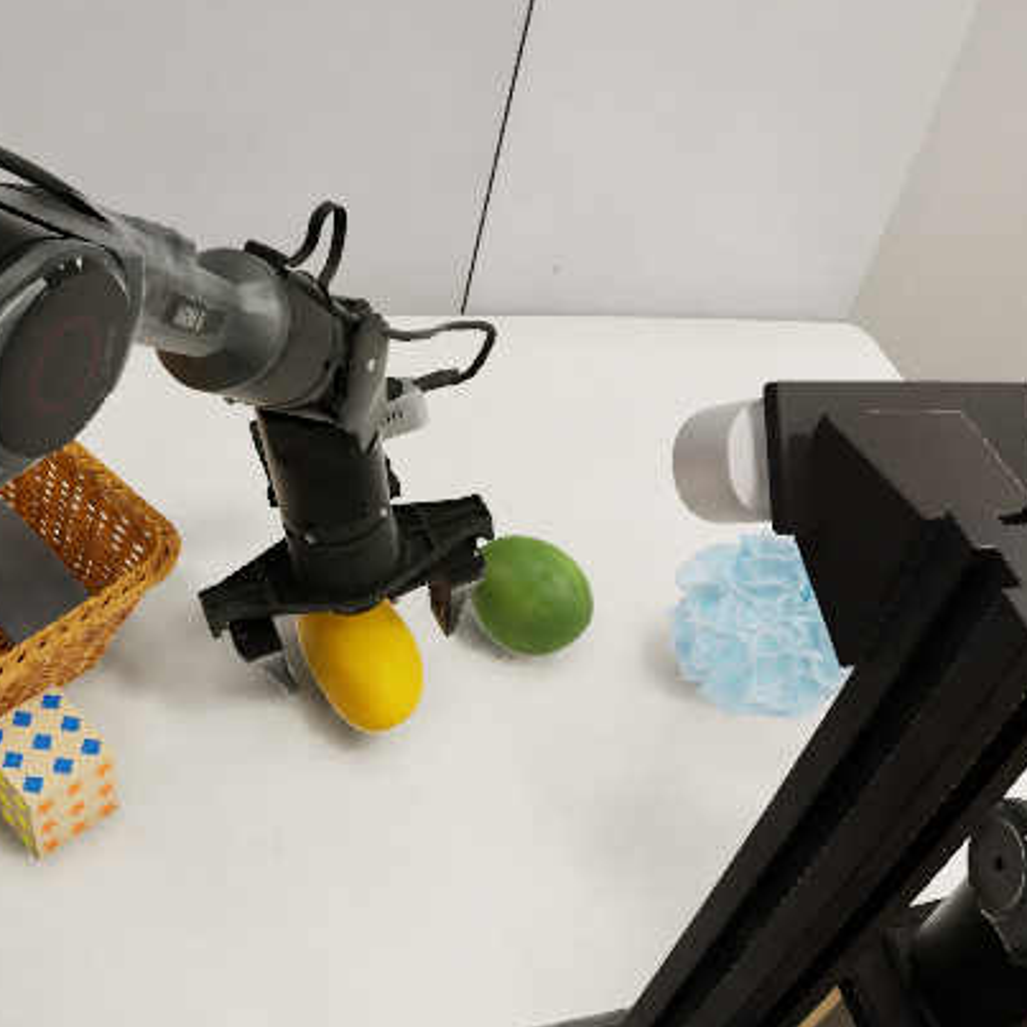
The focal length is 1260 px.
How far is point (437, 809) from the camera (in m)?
0.70
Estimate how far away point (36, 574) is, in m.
0.70
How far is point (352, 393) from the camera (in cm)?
54.0
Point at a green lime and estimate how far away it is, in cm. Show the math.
Location: (544, 610)
Opposite edges: (520, 654), (545, 540)
Apparent size = sqrt((545 - 520)^2 + (654 - 540)^2) = 117 px
Real size ≈ 7.2 cm
Distance = focal length * real size / apparent size = 1260 * 7.2 / 117 = 77.5 cm
